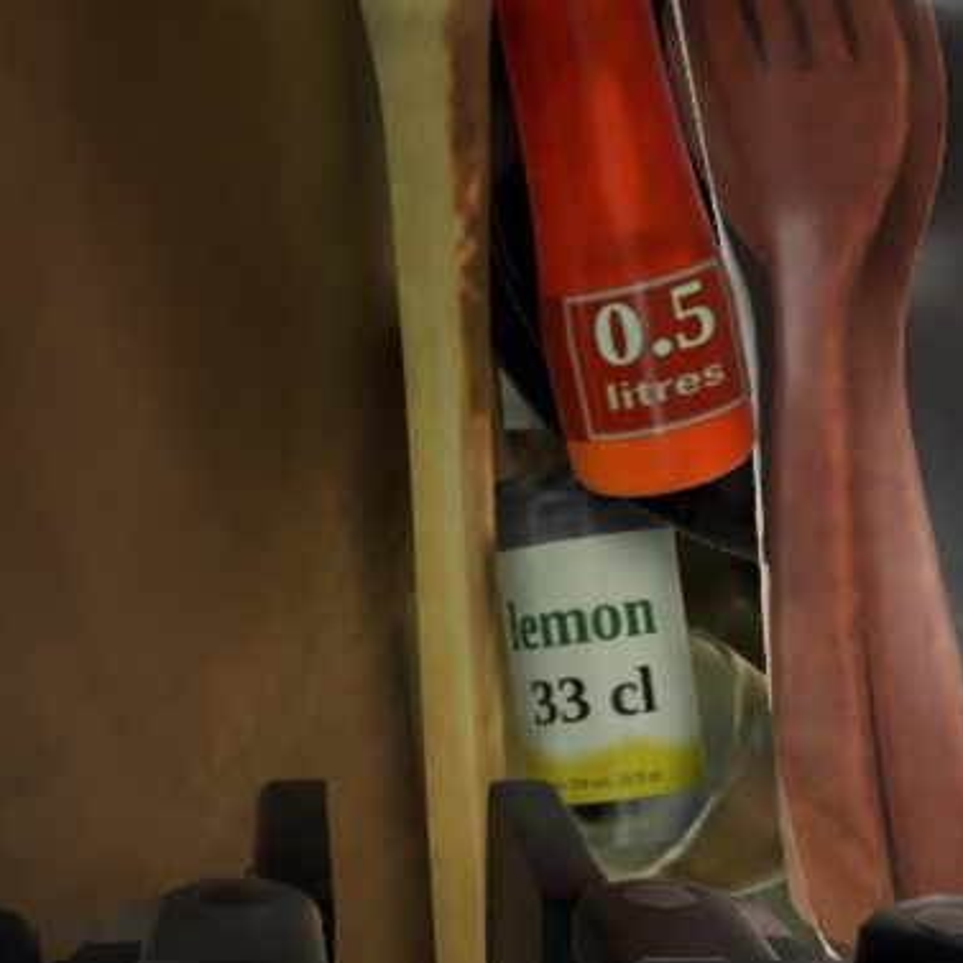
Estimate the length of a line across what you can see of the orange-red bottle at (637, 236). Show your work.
Physical size ~ 2.2 cm
Opposite edges: (536, 254), (709, 224)
Apparent size = sqrt((709 - 536)**2 + (254 - 224)**2) = 176 px
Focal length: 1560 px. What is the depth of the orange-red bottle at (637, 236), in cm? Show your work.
Depth = focal length * physical size / apparent size = 1560 * 2.2 / 176 = 19.5 cm
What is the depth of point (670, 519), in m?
0.23
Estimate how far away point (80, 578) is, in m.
0.16
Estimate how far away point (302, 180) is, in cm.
20.8
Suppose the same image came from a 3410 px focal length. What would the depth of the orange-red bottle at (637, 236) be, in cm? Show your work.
Depth = focal length * physical size / apparent size = 3410 * 2.2 / 176 = 42.6 cm
